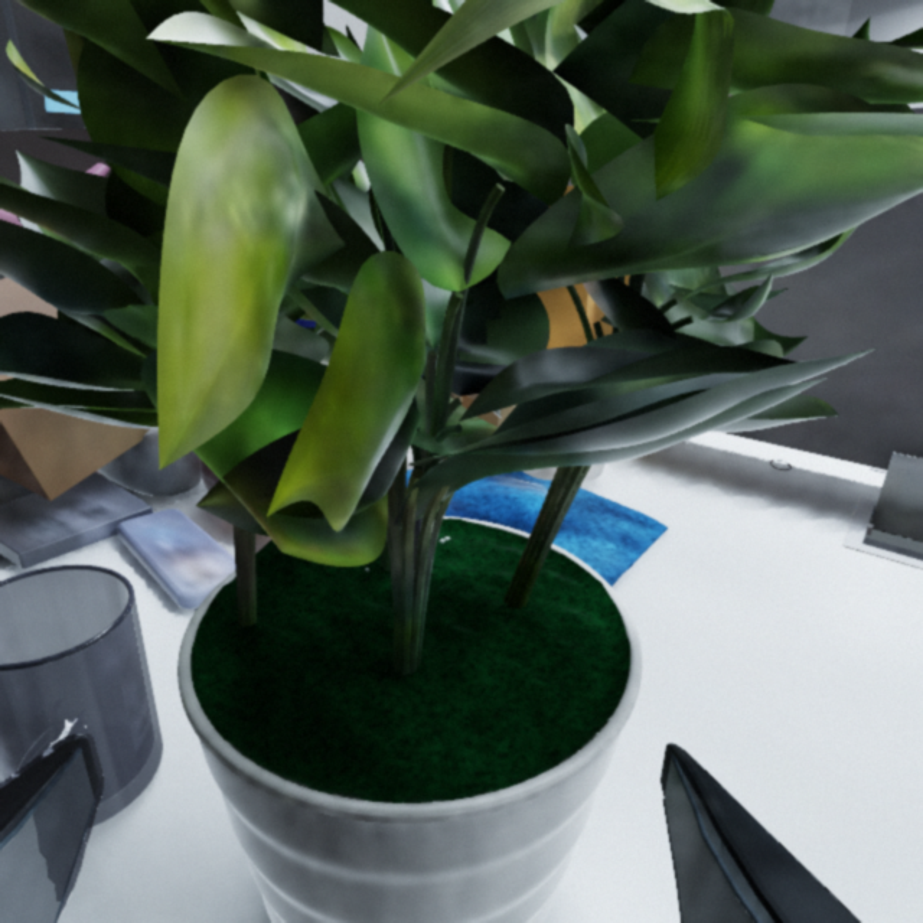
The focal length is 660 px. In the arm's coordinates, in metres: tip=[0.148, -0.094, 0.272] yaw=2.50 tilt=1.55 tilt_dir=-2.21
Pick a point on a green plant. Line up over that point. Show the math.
Green plant: at (403, 678)
Going straight down, the gripper lands: below the image
Error right in the image: about -0.005 m
Error up in the image: about 0.091 m
Image right, in the arm's axes = (cos(yaw), sin(yaw)) = (cos(2.50), sin(2.50)) = (-0.801, 0.598)
Image up, in the arm's axes = (-sin(yaw), cos(yaw)) = (-0.598, -0.801)
Move = error right * image right + error up * image up = -0.005 * (-0.801, 0.598) + 0.091 * (-0.598, -0.801) = (-0.050, -0.076) m
Goal = tip + move = (0.148, -0.094) + (-0.050, -0.076) = (0.098, -0.170) m
Length of the move = sqrt((-0.050)^2 + (-0.076)^2) = 0.091 m
Lined up to begin with (within 0.02 m)? 0.091 >= 0.02, so no
